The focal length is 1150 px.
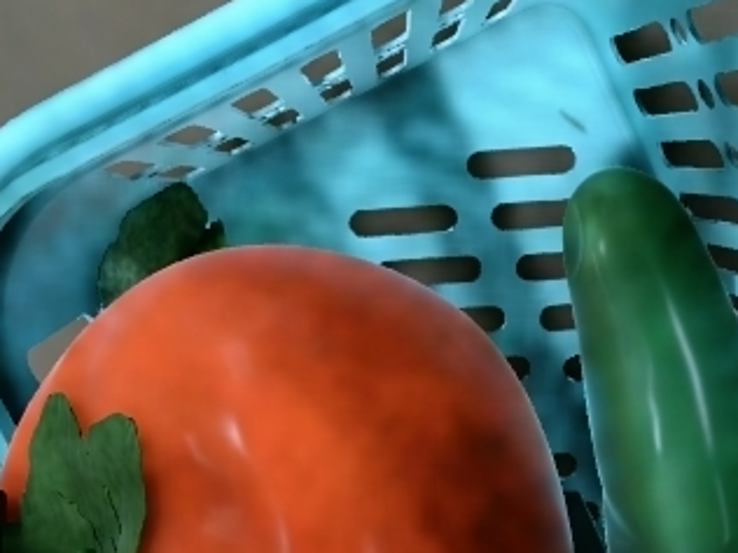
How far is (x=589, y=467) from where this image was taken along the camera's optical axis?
379mm

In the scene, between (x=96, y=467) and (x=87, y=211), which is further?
(x=87, y=211)

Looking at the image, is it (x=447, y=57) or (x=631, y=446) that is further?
(x=447, y=57)

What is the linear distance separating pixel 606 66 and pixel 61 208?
184 millimetres

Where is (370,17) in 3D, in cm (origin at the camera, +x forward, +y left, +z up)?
(22.1, 0.0, 4.9)

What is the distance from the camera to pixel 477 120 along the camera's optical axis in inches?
14.31

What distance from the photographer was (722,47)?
268mm

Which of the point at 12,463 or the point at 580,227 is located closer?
the point at 12,463

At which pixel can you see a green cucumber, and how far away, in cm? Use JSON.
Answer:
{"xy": [645, 248], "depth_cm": 32.8}

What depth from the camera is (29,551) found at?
0.517 feet

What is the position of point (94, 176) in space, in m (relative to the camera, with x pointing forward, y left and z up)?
(0.240, 0.058, 0.021)

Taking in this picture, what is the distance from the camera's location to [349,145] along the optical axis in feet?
1.195

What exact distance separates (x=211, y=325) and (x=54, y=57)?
251mm

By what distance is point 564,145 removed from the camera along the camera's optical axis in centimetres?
36.5

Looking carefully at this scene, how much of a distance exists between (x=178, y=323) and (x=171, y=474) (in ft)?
0.061

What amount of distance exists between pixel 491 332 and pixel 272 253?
0.749 feet

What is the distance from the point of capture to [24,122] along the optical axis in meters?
0.213

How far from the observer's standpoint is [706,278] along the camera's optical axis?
1.091 ft
